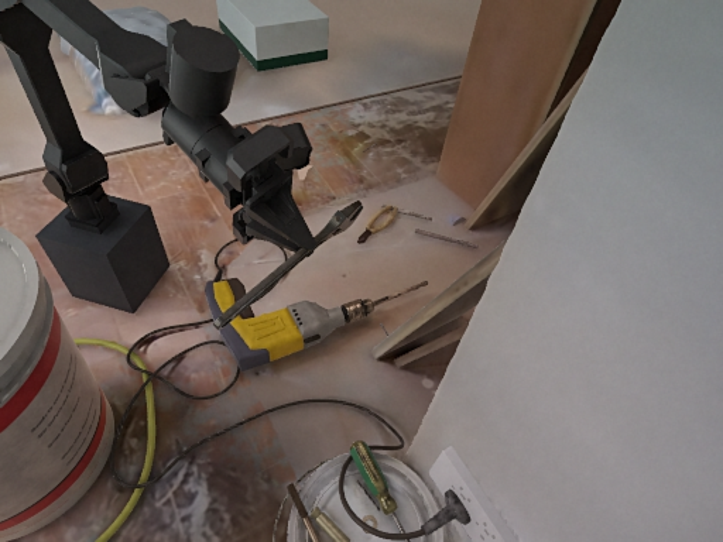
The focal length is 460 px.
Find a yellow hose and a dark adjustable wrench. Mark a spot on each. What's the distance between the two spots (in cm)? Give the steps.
Yellow hose: at (148, 467), depth ≈ 74.5 cm
Dark adjustable wrench: at (343, 215), depth ≈ 47.9 cm
Difference across the image ≈ 49.5 cm
Depth difference = 74.5 - 47.9 = 26.6 cm
Total distance = sqrt(difference across the image^2 + depth difference^2) = sqrt(49.5^2 + 26.6^2) = 56.2 cm
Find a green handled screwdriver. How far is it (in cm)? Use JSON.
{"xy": [366, 458], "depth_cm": 56.7}
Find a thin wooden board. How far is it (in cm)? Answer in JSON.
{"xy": [403, 359], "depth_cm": 88.4}
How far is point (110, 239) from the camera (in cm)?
83.7
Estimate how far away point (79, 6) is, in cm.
49.1
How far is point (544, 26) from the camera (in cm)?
89.7
